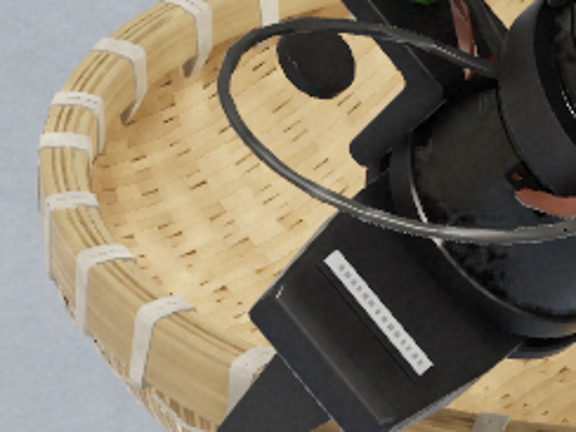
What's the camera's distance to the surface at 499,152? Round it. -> 121 centimeters
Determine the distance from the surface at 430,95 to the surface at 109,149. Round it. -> 24 centimeters
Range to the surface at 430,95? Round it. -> 123 centimeters
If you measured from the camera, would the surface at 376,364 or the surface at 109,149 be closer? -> the surface at 376,364
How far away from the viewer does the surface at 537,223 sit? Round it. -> 122 centimeters
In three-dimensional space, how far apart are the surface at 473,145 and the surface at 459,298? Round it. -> 4 centimeters
